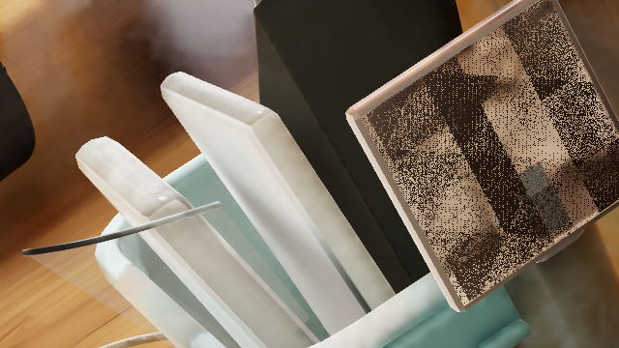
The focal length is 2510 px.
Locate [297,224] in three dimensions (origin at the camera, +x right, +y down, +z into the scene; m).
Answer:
(-0.005, 0.023, 1.129)

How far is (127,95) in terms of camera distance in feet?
6.977

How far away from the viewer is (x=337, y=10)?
44.57 inches

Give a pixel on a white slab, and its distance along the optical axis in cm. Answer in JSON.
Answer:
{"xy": [219, 280], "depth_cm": 111.5}

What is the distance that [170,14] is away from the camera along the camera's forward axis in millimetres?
2281

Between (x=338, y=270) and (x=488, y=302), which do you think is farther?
(x=338, y=270)

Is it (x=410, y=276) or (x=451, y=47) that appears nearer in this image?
(x=451, y=47)

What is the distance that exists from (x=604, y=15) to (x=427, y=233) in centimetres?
27.4

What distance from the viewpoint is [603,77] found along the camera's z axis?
3.821ft

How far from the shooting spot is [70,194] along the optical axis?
1.969m

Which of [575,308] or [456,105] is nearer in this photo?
[456,105]

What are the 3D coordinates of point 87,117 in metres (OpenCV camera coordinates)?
(-0.188, -0.048, 2.127)

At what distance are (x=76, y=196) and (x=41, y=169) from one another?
116mm

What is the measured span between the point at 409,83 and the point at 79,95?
1.359 m

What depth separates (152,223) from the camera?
3.589 ft

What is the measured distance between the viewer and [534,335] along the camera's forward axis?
1073 millimetres

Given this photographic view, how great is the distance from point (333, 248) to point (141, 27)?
120.0cm

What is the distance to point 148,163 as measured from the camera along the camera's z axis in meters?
1.940
